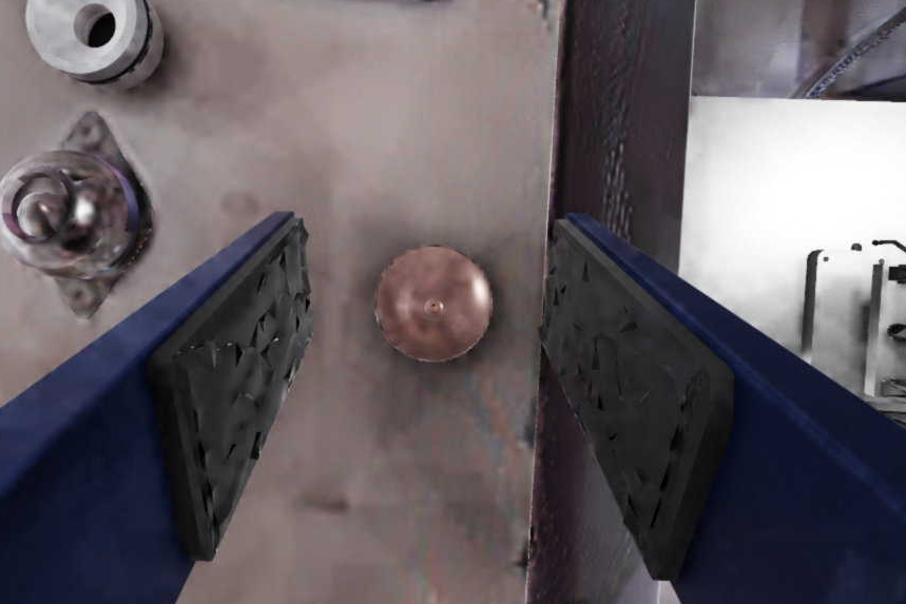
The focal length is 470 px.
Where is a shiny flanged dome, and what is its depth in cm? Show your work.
Pixel: (92, 239)
Endpoints: (26, 267), (129, 163)
Apparent size = sqrt((129 - 26)**2 + (267 - 163)**2) = 146 px
Physical size ~ 3.2 cm
Depth = focal length * physical size / apparent size = 470 * 3.2 / 146 = 10.3 cm
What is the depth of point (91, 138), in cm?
11.5
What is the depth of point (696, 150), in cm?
55.5
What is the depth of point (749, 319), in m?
0.56
